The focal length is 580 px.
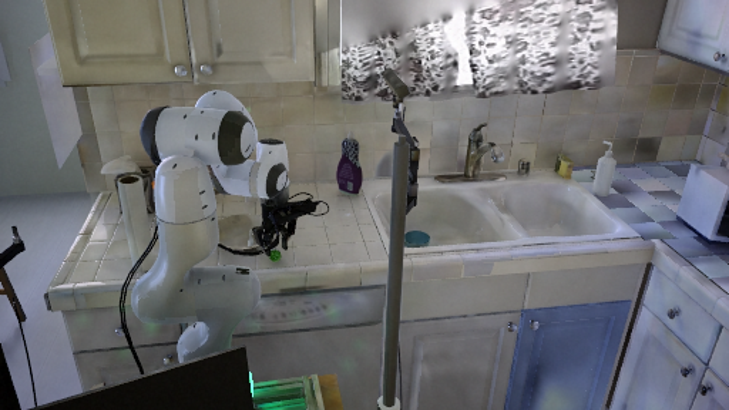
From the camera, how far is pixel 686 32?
205.3 centimetres

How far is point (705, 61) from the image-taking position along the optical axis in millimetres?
1972

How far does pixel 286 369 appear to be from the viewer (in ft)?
5.901

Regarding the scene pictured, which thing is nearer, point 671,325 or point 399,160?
point 399,160

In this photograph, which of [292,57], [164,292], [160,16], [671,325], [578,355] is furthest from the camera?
[578,355]

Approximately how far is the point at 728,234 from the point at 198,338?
1.615 metres

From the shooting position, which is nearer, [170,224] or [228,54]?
[170,224]

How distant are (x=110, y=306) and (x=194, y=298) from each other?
61.8cm

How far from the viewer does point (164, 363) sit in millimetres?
1698

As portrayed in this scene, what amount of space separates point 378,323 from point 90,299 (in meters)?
0.822

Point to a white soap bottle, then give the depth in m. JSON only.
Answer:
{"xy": [601, 172], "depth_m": 2.117}

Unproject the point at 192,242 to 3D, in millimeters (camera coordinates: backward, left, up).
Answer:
(-1075, 319, -70)

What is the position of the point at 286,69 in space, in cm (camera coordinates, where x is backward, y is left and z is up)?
(-168.9, 22.7, 39.7)

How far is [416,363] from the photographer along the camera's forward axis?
1913mm

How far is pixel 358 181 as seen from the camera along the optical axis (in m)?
2.061

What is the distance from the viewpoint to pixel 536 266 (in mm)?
1787

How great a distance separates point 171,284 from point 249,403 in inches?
11.80

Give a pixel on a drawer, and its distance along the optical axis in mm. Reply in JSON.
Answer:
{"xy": [669, 296], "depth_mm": 1796}

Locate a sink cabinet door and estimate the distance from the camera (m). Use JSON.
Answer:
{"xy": [570, 365], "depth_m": 2.034}

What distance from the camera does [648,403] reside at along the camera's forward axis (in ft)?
6.338
